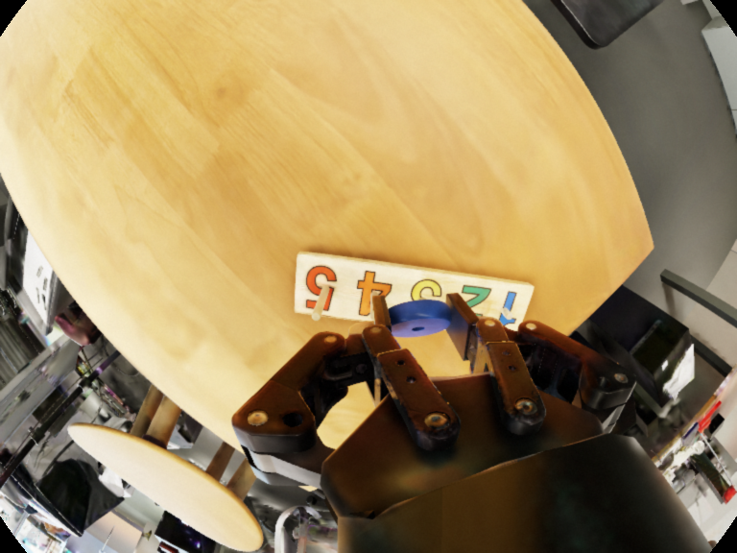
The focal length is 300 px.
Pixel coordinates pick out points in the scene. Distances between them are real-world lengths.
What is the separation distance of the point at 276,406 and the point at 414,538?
5.7 centimetres

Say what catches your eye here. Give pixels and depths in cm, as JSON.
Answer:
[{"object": "stool", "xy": [225, 518], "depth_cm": 39.1}, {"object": "blue ring", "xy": [410, 325], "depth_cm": 15.4}]

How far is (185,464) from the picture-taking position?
33.4 cm

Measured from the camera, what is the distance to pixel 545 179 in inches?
9.07

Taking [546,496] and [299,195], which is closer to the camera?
[546,496]

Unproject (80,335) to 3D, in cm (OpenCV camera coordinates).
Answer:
(-116.7, 23.9, 81.3)

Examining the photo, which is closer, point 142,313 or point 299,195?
point 299,195

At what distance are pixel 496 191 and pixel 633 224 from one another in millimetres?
188

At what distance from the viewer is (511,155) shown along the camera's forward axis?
0.224m

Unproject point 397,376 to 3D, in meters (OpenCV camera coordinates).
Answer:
(0.009, 0.030, 0.086)

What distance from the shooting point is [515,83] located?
0.201 meters

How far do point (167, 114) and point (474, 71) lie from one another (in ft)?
0.886

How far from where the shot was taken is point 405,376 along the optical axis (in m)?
0.086

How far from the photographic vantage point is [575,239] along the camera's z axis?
0.250 m

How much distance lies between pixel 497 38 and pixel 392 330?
25.3cm

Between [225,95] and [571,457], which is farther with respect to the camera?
[225,95]

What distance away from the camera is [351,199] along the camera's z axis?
0.781ft

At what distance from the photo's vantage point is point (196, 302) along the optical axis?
0.885 feet
